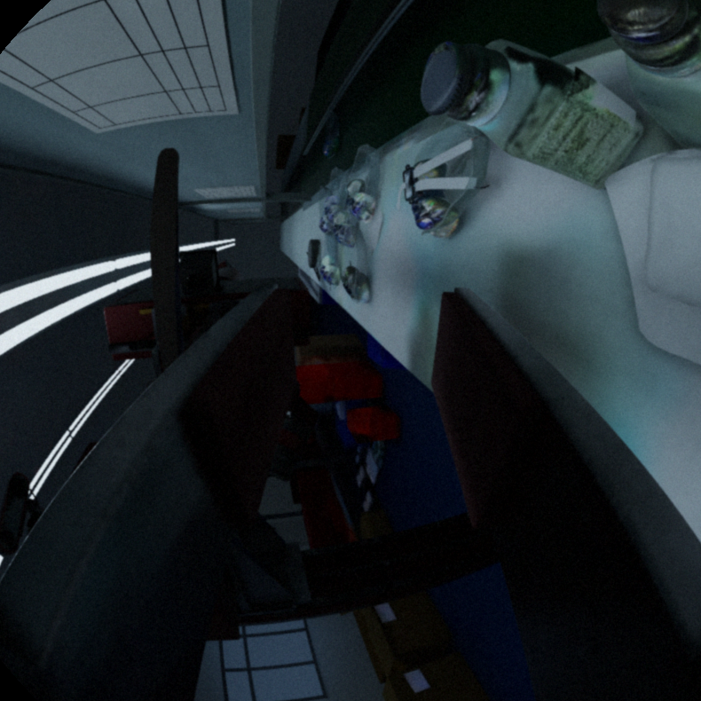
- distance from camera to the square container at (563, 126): 11.4 centimeters
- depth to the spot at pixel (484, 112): 11.8 centimeters
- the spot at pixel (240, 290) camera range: 23.8 centimeters
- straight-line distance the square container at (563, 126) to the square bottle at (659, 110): 5.2 centimeters
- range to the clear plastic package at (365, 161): 56.6 centimeters
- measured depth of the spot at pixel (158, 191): 11.9 centimeters
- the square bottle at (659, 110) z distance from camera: 6.8 centimeters
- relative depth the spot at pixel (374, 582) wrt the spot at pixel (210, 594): 52.8 centimeters
